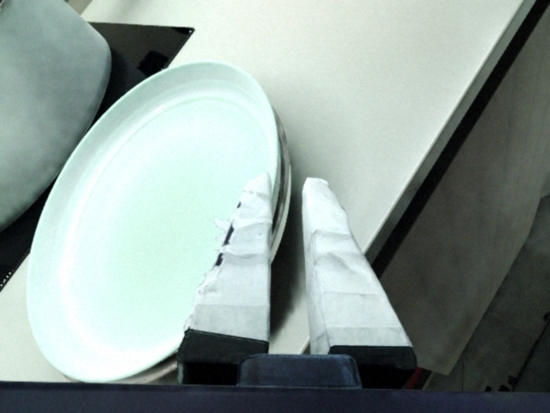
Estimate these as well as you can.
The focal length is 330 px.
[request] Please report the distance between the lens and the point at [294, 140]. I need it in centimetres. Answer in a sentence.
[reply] The point at [294, 140] lies at roughly 20.3cm from the camera.
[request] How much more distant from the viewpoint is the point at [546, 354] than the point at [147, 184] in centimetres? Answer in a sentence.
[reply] The point at [546, 354] is more remote from the camera than the point at [147, 184] by 35.2cm.
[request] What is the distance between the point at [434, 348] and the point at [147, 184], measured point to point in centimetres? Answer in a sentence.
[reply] As the crow flies, the point at [434, 348] to the point at [147, 184] is 42.7cm.
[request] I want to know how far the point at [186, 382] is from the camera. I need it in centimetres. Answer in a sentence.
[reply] The point at [186, 382] sits 6.3cm from the camera.
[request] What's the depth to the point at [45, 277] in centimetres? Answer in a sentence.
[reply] The camera depth at the point at [45, 277] is 22.2cm.
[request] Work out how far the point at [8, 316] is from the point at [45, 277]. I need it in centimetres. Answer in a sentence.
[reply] The distance separating the point at [8, 316] and the point at [45, 277] is roughly 10.0cm.
